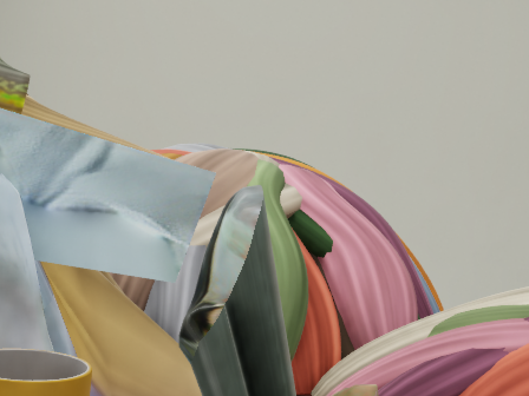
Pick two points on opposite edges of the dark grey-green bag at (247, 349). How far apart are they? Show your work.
Actual size ≈ 6.5 cm
Edges: (187, 360), (287, 343)
Size in the image = √((287 - 187)² + (360 - 343)²) = 101 px
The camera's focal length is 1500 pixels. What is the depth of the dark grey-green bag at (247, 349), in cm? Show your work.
Distance from the camera = focal length · actual size / size in the image = 1500 · 6.5 / 101 = 96.5 cm
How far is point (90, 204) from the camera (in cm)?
102.3
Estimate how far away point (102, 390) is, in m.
1.147
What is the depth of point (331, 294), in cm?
129.7
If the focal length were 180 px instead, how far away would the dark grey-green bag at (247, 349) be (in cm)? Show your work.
Distance from the camera = focal length · actual size / size in the image = 180 · 6.5 / 101 = 11.6 cm
